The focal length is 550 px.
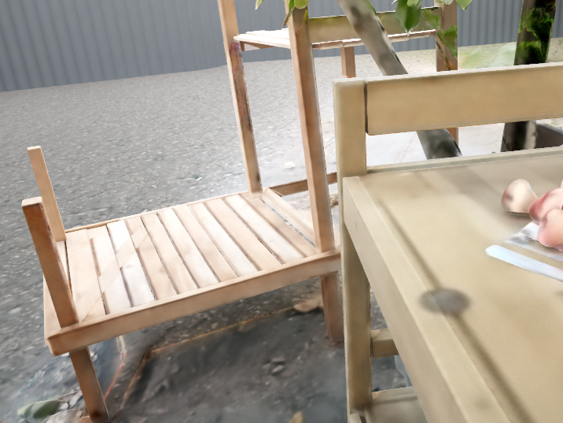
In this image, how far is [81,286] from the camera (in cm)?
149.4

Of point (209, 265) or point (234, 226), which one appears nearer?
point (209, 265)

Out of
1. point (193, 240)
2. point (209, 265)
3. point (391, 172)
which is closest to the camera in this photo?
point (391, 172)

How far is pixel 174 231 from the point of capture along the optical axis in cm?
176.0

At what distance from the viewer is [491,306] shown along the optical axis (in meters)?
0.341

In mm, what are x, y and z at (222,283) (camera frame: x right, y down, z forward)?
(-149, 184, 1400)

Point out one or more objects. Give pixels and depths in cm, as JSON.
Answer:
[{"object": "slatted wooden furniture", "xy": [74, 277], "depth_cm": 154.3}]

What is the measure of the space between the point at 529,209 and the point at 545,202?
0.97 inches

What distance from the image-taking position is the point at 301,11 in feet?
4.189

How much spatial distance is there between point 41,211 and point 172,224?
2.057 feet

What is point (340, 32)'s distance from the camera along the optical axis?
1.320 meters

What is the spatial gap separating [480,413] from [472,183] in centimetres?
33.3

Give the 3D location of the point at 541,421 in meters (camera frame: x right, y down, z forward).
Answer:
(0.123, 0.099, 0.249)

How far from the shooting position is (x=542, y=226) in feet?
1.342

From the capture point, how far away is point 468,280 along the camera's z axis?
0.372m

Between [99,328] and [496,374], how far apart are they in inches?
46.15

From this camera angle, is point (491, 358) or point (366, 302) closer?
point (491, 358)

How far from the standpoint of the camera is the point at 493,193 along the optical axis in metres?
0.515
